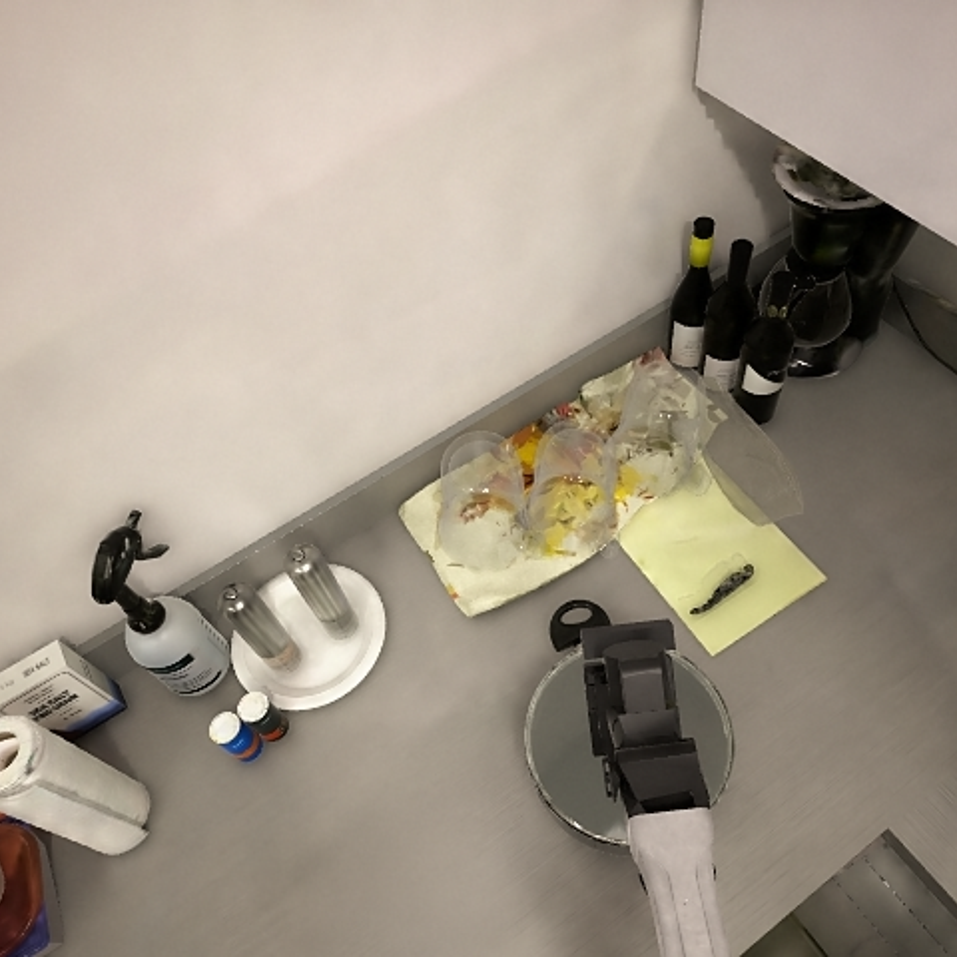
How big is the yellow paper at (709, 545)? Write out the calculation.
Real span ≈ 23.8 cm
Opposite edges: (669, 496), (769, 618)
Apparent span = √((769 − 669)² + (618 − 496)²) = 158 px
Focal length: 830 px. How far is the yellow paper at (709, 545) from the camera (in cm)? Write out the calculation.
Depth = focal length × real span / apparent span = 830 × 23.8 / 158 = 125.0 cm
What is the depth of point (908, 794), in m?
1.03
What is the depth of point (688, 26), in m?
1.03
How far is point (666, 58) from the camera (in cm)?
104.4
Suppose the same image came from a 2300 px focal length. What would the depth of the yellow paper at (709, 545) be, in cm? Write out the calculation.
Depth = focal length × real span / apparent span = 2300 × 23.8 / 158 = 346.5 cm
